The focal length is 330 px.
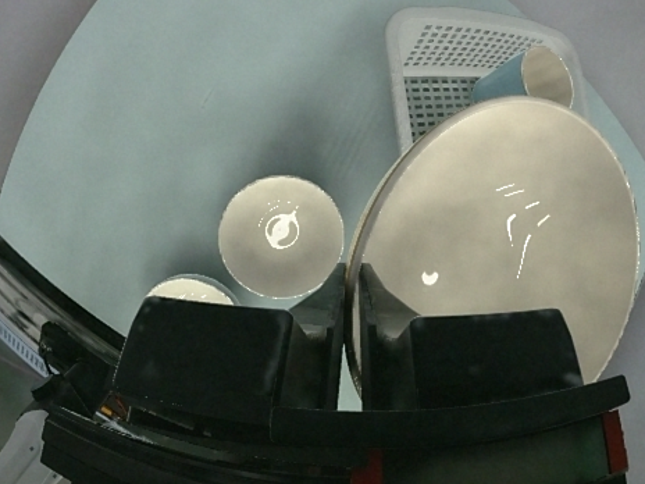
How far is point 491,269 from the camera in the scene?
0.670ft

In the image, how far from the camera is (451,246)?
7.83 inches

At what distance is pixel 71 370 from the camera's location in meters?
0.317

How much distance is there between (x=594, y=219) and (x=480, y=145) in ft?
0.313

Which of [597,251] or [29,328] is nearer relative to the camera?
[597,251]

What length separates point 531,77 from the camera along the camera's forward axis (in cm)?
30.9

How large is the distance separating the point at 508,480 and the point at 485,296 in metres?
0.208

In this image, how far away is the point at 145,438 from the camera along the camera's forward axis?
39.4cm

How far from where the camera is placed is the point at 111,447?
32 millimetres

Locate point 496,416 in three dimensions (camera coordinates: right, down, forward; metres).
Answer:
(0.016, 0.017, 0.025)

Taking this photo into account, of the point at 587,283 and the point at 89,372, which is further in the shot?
the point at 89,372

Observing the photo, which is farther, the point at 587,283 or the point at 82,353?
the point at 82,353

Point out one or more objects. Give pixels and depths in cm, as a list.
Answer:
- small white bowl (267, 223): 35.5 cm
- white plastic basket (417, 18): 24.7 cm

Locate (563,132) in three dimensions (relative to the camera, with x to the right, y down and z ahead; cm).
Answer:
(12.7, -5.6, 13.3)

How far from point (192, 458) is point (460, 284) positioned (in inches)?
7.98

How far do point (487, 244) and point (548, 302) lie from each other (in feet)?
0.216

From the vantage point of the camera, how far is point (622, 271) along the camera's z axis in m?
0.145

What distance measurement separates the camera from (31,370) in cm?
35.9
